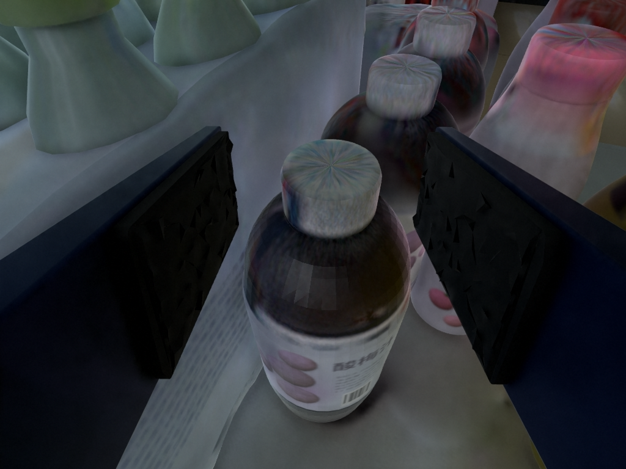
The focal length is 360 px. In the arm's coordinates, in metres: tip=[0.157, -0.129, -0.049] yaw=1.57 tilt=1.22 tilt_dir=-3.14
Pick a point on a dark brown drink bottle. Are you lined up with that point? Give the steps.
Dark brown drink bottle: pixel (334, 295)
Where the gripper would land if lowered vertically: (325, 256)
Error right in the picture ~ 0.003 m
Error up in the picture ~ -0.008 m
Picture right, in the arm's axes = (cos(yaw), sin(yaw)) = (cos(1.57), sin(1.57)) = (0.001, 1.000)
Picture up, in the arm's axes = (-sin(yaw), cos(yaw)) = (-1.000, 0.001)
Move = error right * picture right + error up * picture up = 0.003 * (0.001, 1.000) + (-0.008) * (-1.000, 0.001) = (0.008, 0.003) m
New position = tip + move = (0.157, -0.129) + (0.008, 0.003) = (0.165, -0.126) m
Length of the move = sqrt(0.008**2 + 0.003**2) = 0.009 m
Lined up (within 0.02 m)? 0.009 < 0.02, so yes
